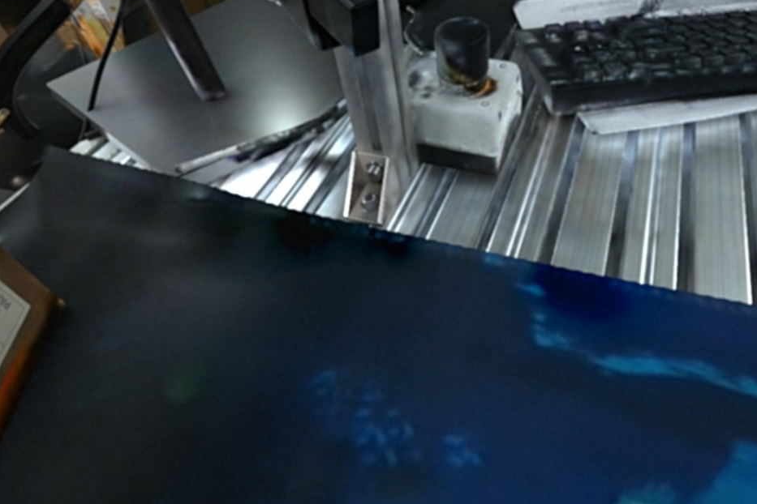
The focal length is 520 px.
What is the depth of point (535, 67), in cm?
42.5
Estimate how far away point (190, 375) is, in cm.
27.1
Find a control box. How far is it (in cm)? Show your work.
Position in the image: (463, 117)
Opposite edges: (449, 168), (477, 19)
Apparent size = sqrt((477 - 449)^2 + (168 - 19)^2) = 152 px
Physical size ≈ 10.2 cm
Distance from the camera = focal length * physical size / apparent size = 520 * 10.2 / 152 = 34.9 cm
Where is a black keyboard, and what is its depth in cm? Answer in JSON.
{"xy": [669, 39], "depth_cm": 42.9}
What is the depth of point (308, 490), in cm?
23.0
